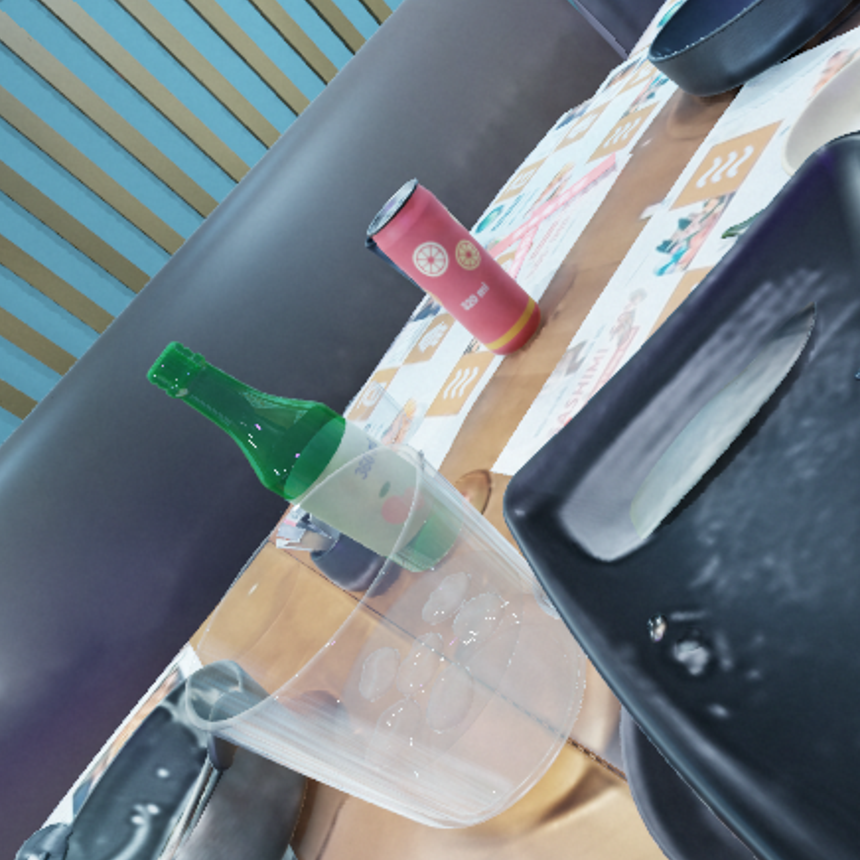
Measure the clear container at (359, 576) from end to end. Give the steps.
True size ≈ 17.0 cm
Endpoints: (262, 544), (518, 800)
Apparent size = √((518 - 262)² + (800 - 544)²) = 362 px
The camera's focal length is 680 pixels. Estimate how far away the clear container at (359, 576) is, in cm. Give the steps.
Distance from the camera = focal length × true size / apparent size = 680 × 17.0 / 362 = 31.9 cm
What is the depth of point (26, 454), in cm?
119.1
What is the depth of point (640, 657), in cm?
14.5
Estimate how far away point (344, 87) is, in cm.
145.9
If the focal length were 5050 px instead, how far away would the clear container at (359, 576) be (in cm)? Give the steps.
Distance from the camera = focal length × true size / apparent size = 5050 × 17.0 / 362 = 237.2 cm
